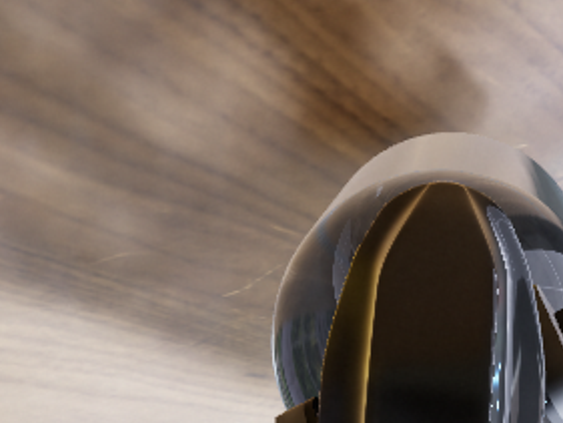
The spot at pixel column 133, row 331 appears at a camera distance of 37.0cm.
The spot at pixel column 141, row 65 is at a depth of 25.0cm.
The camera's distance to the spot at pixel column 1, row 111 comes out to 24.7cm.
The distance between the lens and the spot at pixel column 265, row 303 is 39.0cm.
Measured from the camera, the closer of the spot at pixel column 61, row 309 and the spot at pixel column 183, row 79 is the spot at pixel column 183, row 79.
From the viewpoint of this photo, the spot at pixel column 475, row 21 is 28.3cm away.
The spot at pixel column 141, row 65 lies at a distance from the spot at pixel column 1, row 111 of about 2.7cm.
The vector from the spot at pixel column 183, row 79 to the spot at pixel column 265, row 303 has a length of 14.1cm.
